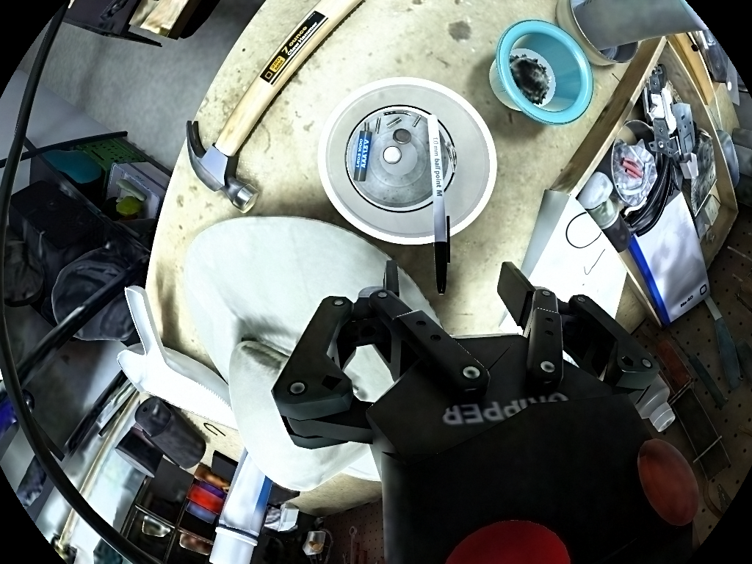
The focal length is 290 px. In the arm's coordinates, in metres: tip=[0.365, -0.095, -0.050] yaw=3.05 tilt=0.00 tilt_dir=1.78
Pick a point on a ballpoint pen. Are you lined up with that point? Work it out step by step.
Ballpoint pen: at (443, 251)
Spot straight below the gripper: (442, 258)
Error right in the picture: about 0.001 m
Error up in the picture: about 0.003 m
Picture right, in the arm's axes = (cos(yaw), sin(yaw)) = (cos(3.05), sin(3.05)) = (-0.996, 0.091)
Picture up, in the arm's axes = (-sin(yaw), cos(yaw)) = (-0.091, -0.996)
Move = error right * picture right + error up * picture up = 0.001 * (-0.996, 0.091) + 0.003 * (-0.091, -0.996) = (-0.001, -0.003) m
New position = tip + move = (0.365, -0.095) + (-0.001, -0.003) = (0.364, -0.098) m
Distance to move = sqrt((-0.001)^2 + (-0.003)^2) = 0.003 m
Lined up (within 0.02 m)? 0.003 < 0.02, so yes
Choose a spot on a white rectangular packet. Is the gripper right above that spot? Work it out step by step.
White rectangular packet: at (683, 280)
Spot straight below the gripper: (442, 258)
Error right in the picture: about 0.338 m
Error up in the picture: about -0.030 m
Picture right, in the arm's axes = (cos(yaw), sin(yaw)) = (cos(3.05), sin(3.05)) = (-0.996, 0.091)
Picture up, in the arm's axes = (-sin(yaw), cos(yaw)) = (-0.091, -0.996)
Move = error right * picture right + error up * picture up = 0.338 * (-0.996, 0.091) + (-0.030) * (-0.091, -0.996) = (-0.334, 0.061) m
New position = tip + move = (0.365, -0.095) + (-0.334, 0.061) = (0.031, -0.034) m
Distance to move = sqrt((-0.334)^2 + 0.061^2) = 0.340 m
Lined up (within 0.02 m)? 0.340 >= 0.02, so no
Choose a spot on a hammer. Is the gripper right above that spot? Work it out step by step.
Hammer: at (286, 59)
Spot straight below the gripper: (442, 258)
Error right in the picture: about -0.116 m
Error up in the picture: about 0.153 m
Picture right, in the arm's axes = (cos(yaw), sin(yaw)) = (cos(3.05), sin(3.05)) = (-0.996, 0.091)
Picture up, in the arm's axes = (-sin(yaw), cos(yaw)) = (-0.091, -0.996)
Move = error right * picture right + error up * picture up = -0.116 * (-0.996, 0.091) + 0.153 * (-0.091, -0.996) = (0.102, -0.163) m
New position = tip + move = (0.365, -0.095) + (0.102, -0.163) = (0.467, -0.258) m
Distance to move = sqrt(0.102^2 + (-0.163)^2) = 0.192 m
Lined up (within 0.02 m)? 0.192 >= 0.02, so no
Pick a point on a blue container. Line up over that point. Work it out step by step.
Blue container: at (532, 36)
Spot straight below the gripper: (442, 258)
Error right in the picture: about 0.071 m
Error up in the picture: about 0.168 m
Picture right, in the arm's axes = (cos(yaw), sin(yaw)) = (cos(3.05), sin(3.05)) = (-0.996, 0.091)
Picture up, in the arm's axes = (-sin(yaw), cos(yaw)) = (-0.091, -0.996)
Move = error right * picture right + error up * picture up = 0.071 * (-0.996, 0.091) + 0.168 * (-0.091, -0.996) = (-0.086, -0.161) m
New position = tip + move = (0.365, -0.095) + (-0.086, -0.161) = (0.279, -0.256) m
Distance to move = sqrt((-0.086)^2 + (-0.161)^2) = 0.183 m
Lined up already (within 0.02 m)? 0.183 >= 0.02, so no
